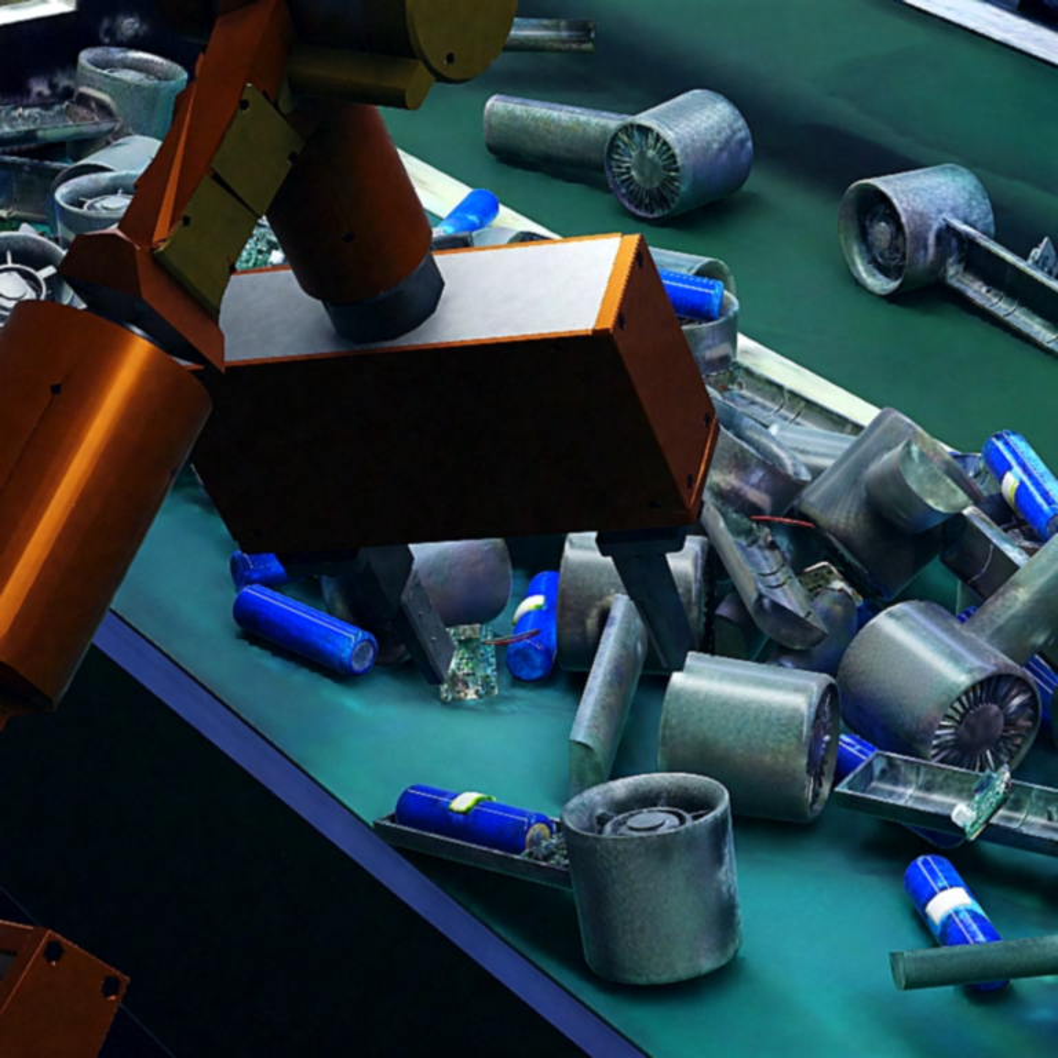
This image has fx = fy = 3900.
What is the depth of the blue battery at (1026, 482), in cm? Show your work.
Physical size ≈ 1.9 cm
Edge pixels: (1005, 499), (1046, 467)
Apparent size = √((1046 − 1005)² + (499 − 467)²) = 52 px
Distance = focal length × physical size / apparent size = 3900 × 1.9 / 52 = 142.5 cm
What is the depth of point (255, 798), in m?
2.912
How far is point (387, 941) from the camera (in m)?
2.722
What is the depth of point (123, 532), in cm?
101.1
